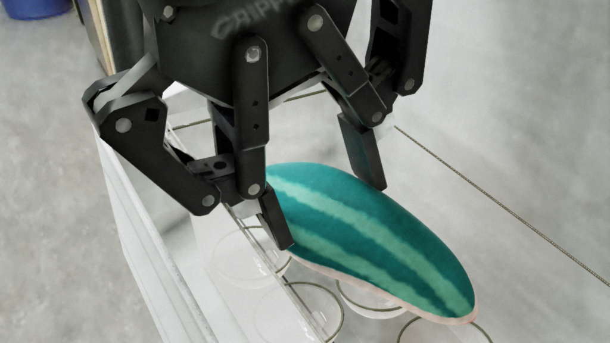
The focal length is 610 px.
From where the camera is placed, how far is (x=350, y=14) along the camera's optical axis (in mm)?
224

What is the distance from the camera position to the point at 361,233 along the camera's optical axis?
262mm

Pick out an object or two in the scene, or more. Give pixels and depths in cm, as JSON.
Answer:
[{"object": "watermelon plush toy", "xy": [410, 266], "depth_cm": 25.6}]

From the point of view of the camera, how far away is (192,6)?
192mm

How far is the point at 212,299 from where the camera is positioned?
32.3 centimetres

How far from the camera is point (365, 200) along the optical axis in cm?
26.8

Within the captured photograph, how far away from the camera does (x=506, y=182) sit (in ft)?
0.992

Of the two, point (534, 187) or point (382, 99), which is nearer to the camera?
point (382, 99)

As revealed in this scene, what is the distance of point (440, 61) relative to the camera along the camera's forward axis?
1.054ft

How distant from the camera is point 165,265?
0.226 meters

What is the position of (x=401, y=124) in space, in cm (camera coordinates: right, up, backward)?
(5.9, 2.9, -37.1)

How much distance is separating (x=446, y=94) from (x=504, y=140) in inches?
1.77

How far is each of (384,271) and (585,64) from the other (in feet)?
0.384

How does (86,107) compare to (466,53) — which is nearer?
(86,107)

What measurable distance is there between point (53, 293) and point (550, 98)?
2039 mm

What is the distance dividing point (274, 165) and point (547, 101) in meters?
0.132

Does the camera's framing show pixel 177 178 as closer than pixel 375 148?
Yes

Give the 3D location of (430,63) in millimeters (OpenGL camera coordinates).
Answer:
(68, 59, -329)
